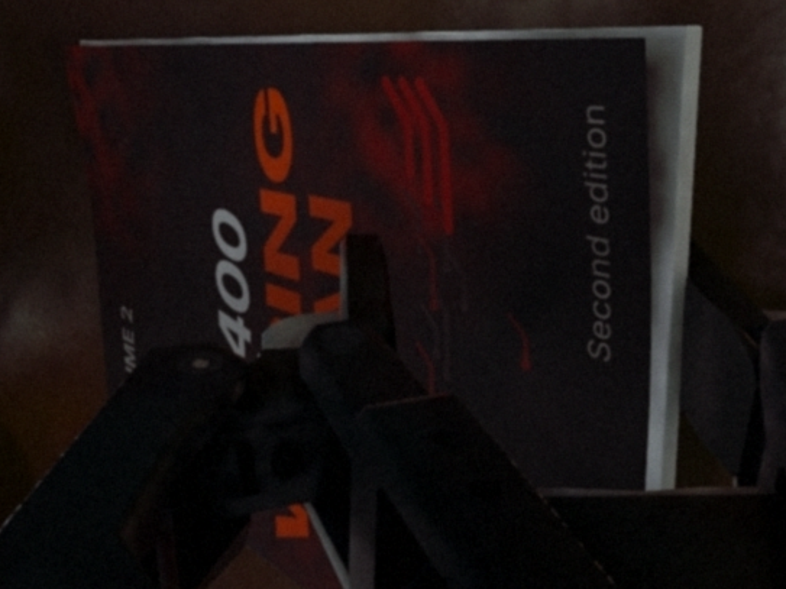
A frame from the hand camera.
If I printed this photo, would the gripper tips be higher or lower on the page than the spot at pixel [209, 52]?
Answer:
Lower.
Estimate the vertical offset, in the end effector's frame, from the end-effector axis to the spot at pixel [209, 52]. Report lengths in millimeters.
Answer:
27 up
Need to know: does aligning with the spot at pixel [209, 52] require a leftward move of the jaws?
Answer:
Yes.
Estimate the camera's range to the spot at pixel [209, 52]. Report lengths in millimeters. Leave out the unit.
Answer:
230
